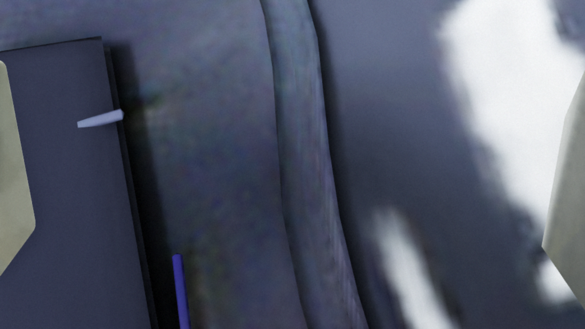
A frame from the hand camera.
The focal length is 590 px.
<question>Along the hand's own axes, what displacement gets it to the spot at pixel [407, 272] in cm?</question>
<answer>2.6 cm right, 4.9 cm down, 4.4 cm forward</answer>
<question>The distance from the gripper fingertips to the spot at pixel [204, 160] is what in cm?</question>
<answer>5.5 cm</answer>
<question>How far is it, along the gripper's heading, from the fingertips to the spot at pixel [268, 29] in cm?</question>
<answer>6.9 cm</answer>
